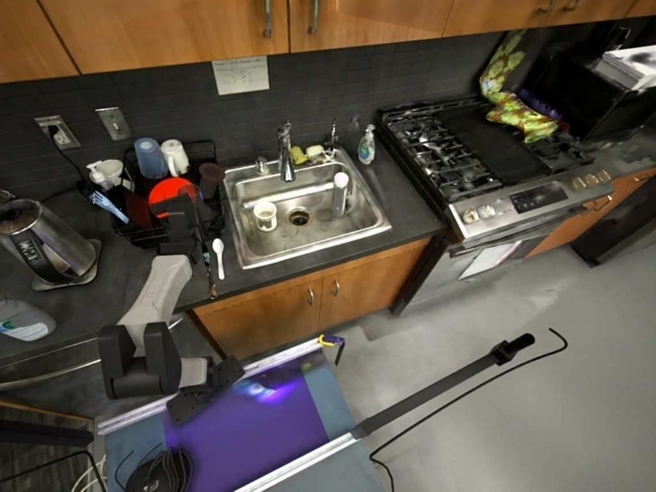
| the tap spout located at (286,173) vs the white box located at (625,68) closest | The tap spout |
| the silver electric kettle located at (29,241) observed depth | 73 centimeters |
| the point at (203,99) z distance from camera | 106 centimeters |
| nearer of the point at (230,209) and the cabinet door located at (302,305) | The point at (230,209) |
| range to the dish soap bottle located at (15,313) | 72 centimeters |
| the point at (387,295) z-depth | 159 centimeters |
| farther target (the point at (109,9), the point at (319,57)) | The point at (319,57) |
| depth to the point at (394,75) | 126 centimeters |
